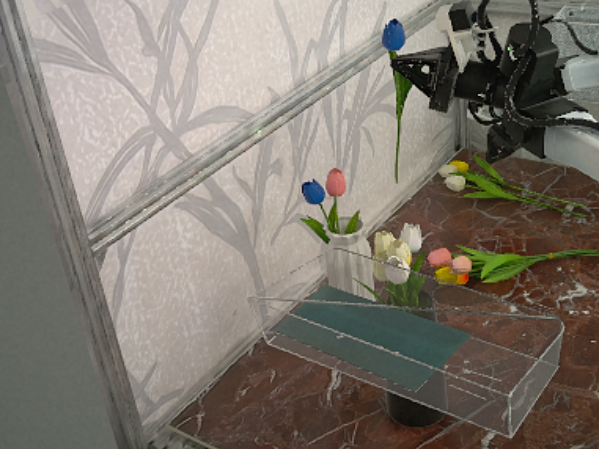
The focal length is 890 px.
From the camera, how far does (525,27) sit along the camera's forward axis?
1231 mm

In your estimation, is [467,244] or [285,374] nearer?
[285,374]

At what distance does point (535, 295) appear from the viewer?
5.492ft

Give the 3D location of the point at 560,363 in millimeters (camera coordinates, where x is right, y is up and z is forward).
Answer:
(433, -231, 1507)

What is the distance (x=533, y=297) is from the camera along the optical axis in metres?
1.670

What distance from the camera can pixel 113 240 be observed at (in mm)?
1288

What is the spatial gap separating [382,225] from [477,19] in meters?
0.774

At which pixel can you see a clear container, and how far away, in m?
(481,374), 0.998 m

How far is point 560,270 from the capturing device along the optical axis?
1.733m

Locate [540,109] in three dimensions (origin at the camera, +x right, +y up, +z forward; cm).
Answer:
(32.4, 15.6, 122.5)

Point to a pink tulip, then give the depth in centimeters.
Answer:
[337, 181], 146.4 centimeters

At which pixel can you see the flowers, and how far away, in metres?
[491,269], 1.685 metres

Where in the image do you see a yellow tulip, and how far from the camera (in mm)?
[459,167], 2085 mm

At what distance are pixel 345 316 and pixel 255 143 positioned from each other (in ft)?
1.661

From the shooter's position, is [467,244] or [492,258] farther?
[467,244]

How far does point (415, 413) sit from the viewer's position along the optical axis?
4.573ft

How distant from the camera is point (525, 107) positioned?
126.0 cm

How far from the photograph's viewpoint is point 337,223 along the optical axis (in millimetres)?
1506

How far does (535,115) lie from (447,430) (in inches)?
20.16

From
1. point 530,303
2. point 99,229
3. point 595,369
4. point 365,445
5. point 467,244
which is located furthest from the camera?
point 467,244

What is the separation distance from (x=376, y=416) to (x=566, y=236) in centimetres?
63.7
